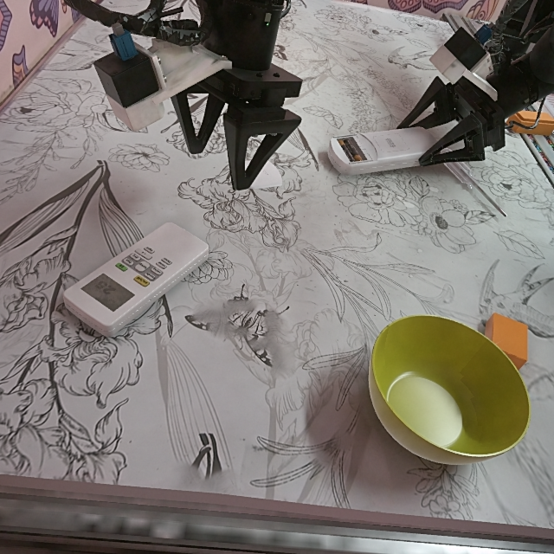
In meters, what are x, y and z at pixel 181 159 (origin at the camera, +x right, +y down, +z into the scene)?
(-0.109, -0.134, 0.547)

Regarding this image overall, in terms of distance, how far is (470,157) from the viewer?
59.4 cm

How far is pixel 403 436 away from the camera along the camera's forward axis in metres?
0.309

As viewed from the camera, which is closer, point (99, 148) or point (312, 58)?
point (99, 148)

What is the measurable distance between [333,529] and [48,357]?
235mm

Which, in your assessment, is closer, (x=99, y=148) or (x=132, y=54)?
(x=132, y=54)

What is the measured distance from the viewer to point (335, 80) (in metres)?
0.775

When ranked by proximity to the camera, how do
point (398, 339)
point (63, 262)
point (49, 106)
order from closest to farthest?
point (398, 339) → point (63, 262) → point (49, 106)

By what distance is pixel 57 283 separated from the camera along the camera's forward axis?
0.396 meters

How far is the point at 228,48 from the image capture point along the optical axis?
1.189 ft

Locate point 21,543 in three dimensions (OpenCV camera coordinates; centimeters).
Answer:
(-17.1, 17.8, 32.1)

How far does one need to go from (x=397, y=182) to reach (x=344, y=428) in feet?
1.144

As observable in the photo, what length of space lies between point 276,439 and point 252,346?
0.079m

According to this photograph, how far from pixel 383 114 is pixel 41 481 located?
637mm

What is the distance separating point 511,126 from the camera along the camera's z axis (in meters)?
0.602

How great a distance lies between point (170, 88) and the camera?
346 mm

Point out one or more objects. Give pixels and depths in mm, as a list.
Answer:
- lime green bowl (441, 375): 386 mm
- screwdriver (468, 176): 605 mm
- white remote control (139, 281): 389 mm

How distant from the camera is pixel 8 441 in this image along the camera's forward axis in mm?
303
